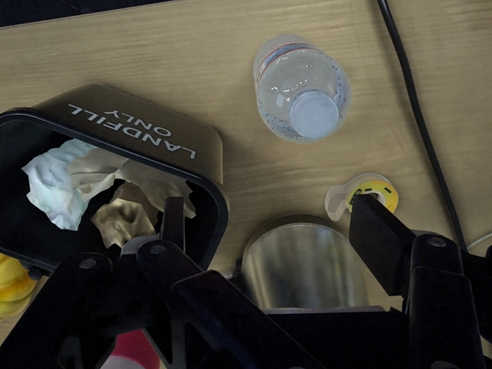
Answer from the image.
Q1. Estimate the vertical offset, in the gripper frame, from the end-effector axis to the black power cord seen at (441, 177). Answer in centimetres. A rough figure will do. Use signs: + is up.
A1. -8

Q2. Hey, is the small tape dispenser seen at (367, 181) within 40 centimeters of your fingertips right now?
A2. yes

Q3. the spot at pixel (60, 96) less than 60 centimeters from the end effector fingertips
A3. yes

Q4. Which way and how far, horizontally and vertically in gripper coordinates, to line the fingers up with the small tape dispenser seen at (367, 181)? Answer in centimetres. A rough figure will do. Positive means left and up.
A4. -16, -9

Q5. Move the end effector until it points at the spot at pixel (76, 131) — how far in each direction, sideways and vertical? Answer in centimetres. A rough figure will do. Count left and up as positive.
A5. 11, 0

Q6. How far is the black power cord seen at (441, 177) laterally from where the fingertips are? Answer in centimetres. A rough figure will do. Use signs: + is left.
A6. -23

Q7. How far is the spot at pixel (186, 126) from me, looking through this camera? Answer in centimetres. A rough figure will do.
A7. 41

